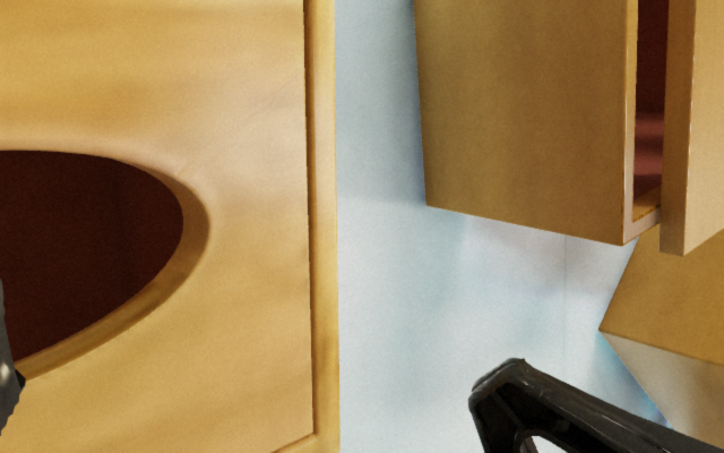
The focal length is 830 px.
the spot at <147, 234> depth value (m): 0.218
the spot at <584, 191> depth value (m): 0.273
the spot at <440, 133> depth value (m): 0.309
